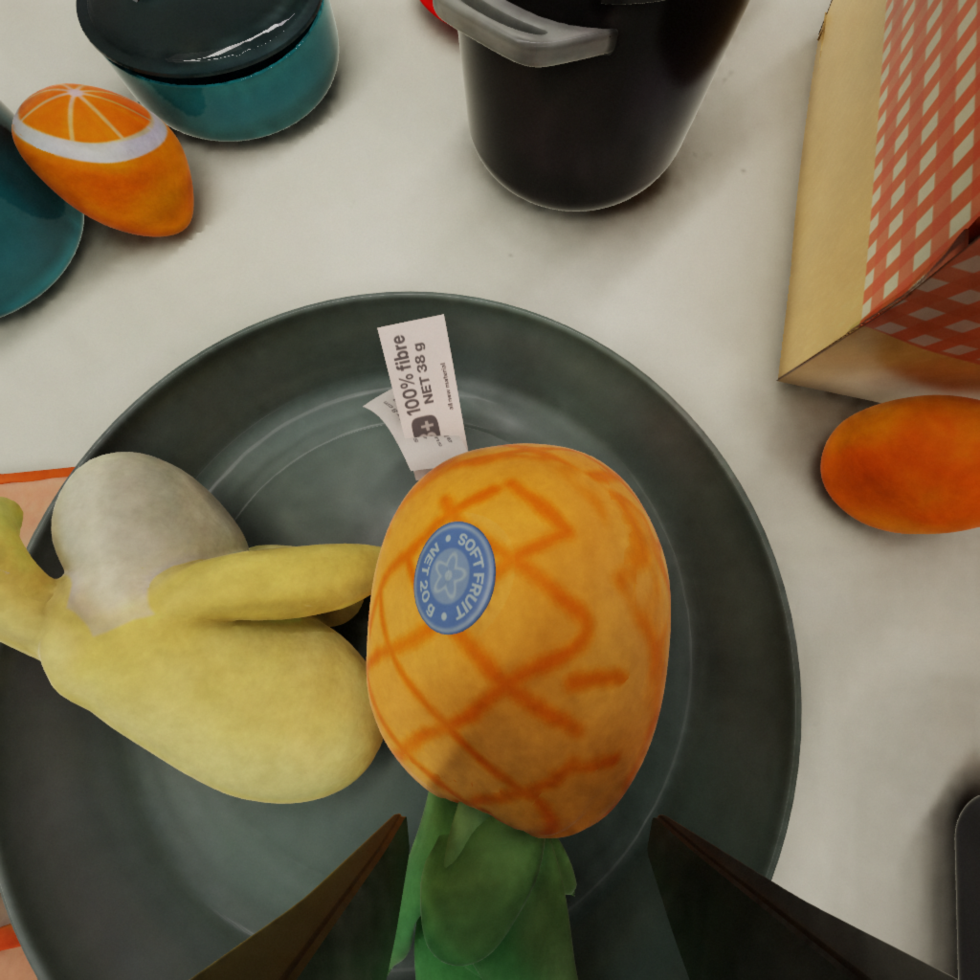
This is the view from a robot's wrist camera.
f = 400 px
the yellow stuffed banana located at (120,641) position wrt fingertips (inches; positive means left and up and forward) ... [3.9, 1.3, 0.8]
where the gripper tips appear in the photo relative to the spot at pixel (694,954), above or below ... above
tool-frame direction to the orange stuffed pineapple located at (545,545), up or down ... up
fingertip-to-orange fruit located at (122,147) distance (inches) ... 11.0
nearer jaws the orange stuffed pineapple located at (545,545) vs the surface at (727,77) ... orange stuffed pineapple
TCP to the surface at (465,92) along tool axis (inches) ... 6.5
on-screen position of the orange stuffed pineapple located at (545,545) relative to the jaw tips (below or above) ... above
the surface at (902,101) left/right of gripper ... right
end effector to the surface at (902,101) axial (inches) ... 4.0
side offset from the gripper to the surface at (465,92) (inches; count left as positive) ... 0.8
